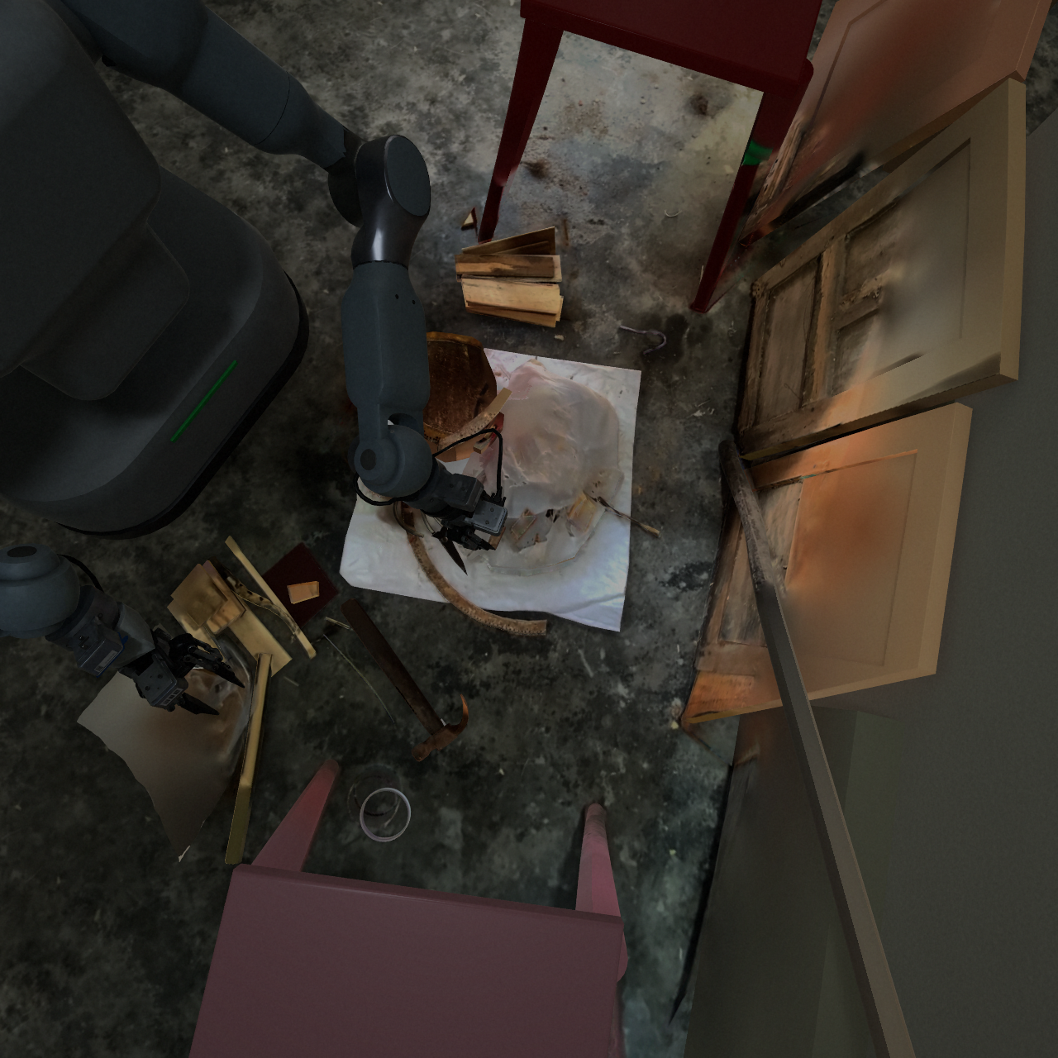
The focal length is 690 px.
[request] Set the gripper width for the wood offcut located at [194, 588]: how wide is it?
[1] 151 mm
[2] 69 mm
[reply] [2]
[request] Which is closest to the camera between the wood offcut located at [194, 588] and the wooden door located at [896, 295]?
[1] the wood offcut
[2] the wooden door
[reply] [2]
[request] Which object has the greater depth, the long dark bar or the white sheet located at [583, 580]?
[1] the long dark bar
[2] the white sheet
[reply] [2]
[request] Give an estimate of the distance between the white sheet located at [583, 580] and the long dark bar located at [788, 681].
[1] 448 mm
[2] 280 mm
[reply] [1]
